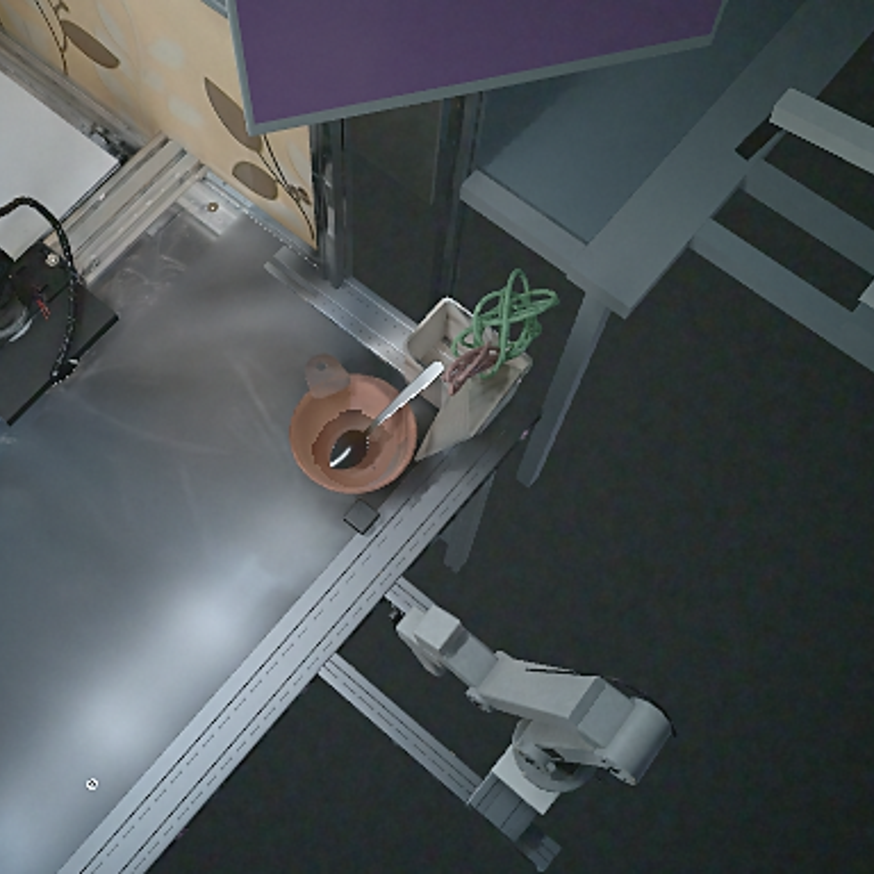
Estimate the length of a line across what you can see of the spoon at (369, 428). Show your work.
Real size ≈ 16.8 cm
Edge pixels: (332, 466), (436, 361)
Size in pixels = √((436 - 332)² + (466 - 361)²) = 148 px
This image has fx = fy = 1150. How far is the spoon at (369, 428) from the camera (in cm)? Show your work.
Distance from the camera = focal length · real size / size in pixels = 1150 · 16.8 / 148 = 130.5 cm
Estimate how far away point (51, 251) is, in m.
1.388
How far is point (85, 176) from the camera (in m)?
1.450
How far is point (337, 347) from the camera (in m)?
1.353
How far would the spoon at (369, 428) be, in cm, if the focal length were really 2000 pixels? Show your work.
Distance from the camera = focal length · real size / size in pixels = 2000 · 16.8 / 148 = 227.0 cm
